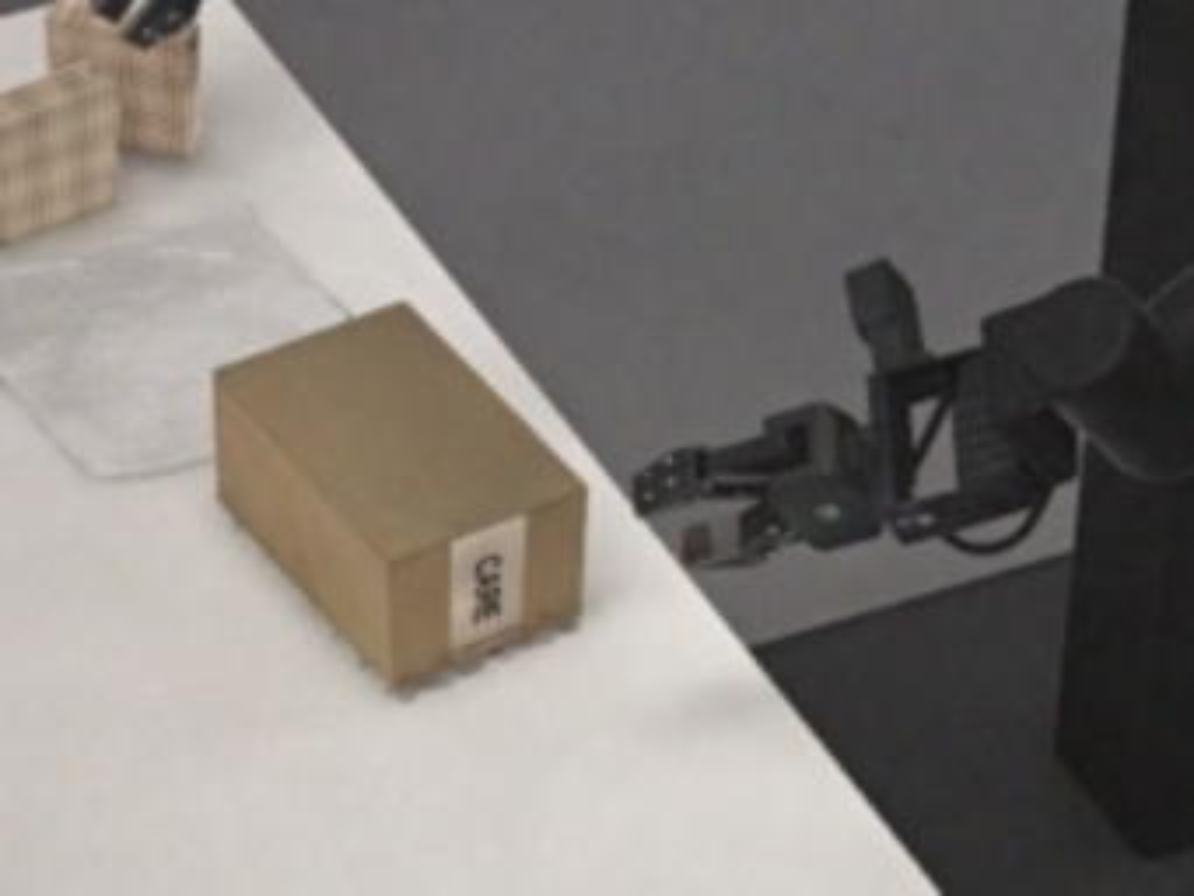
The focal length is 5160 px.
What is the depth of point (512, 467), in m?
3.162
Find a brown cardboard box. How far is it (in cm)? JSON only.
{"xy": [372, 432], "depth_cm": 318.1}
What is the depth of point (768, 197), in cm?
494.1
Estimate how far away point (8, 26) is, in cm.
370.4
